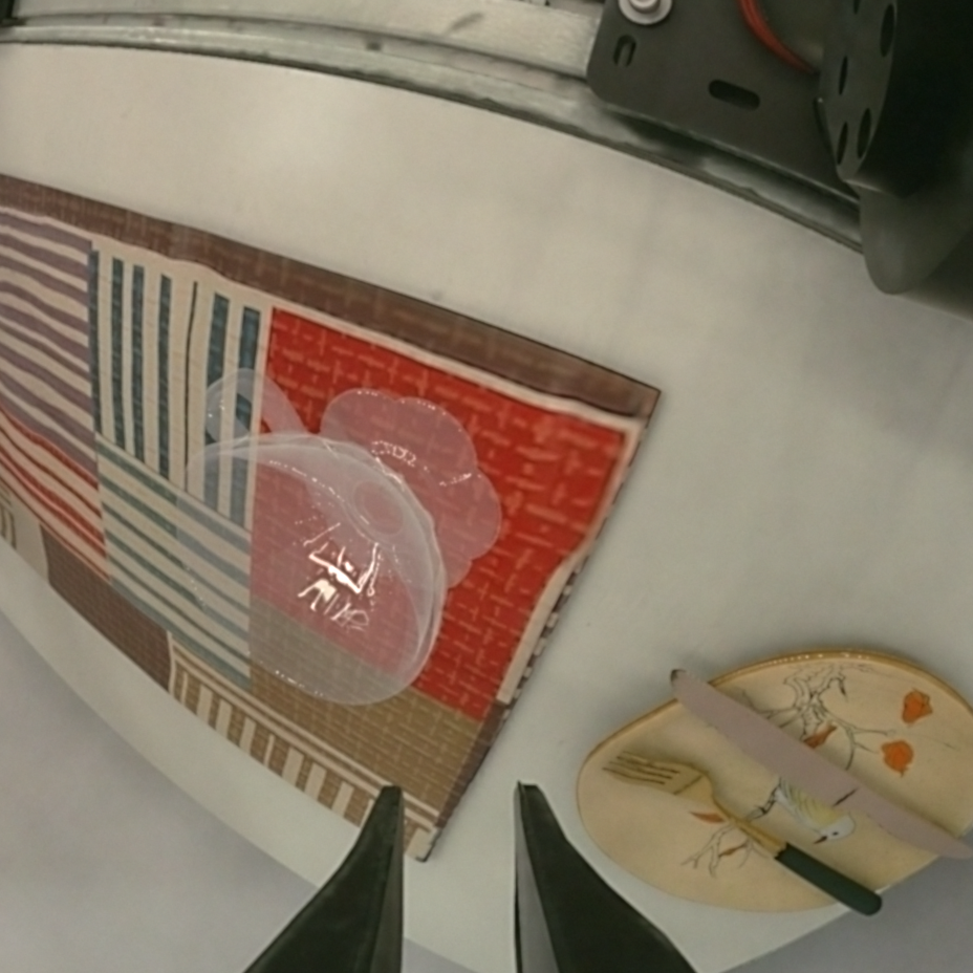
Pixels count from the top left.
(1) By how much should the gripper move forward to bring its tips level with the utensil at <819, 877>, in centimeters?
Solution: Roughly 6.6 cm ahead of the tips.
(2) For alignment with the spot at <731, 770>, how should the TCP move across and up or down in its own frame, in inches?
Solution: It's 5.1 in to the right and 2.6 in down in the gripper's frame.
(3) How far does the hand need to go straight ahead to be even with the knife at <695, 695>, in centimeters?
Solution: I'd say 7.0 cm.
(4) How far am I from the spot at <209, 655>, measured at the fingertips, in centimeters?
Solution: 32.7 cm.
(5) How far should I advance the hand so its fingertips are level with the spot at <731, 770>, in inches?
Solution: About 3.9 in, forward only.
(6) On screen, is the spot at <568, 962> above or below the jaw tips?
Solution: The spot at <568, 962> appears below the jaw tips in the shot.
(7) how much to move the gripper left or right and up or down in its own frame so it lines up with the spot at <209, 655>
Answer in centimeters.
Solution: To line the gripper up with the spot at <209, 655> in its own frame, it should move 17.3 cm to the left and 8.1 cm down.
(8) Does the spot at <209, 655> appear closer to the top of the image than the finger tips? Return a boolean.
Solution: True.
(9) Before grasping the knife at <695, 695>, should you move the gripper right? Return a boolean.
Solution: True
